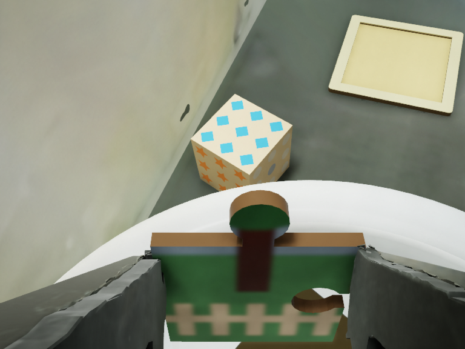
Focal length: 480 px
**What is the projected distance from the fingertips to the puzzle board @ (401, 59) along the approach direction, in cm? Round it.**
41 cm

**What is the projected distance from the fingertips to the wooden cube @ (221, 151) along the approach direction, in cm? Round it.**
27 cm

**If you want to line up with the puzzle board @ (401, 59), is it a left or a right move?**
Right

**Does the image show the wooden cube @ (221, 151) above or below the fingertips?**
Above

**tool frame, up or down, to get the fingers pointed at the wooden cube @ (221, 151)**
Down

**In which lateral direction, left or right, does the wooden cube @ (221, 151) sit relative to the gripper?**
Left

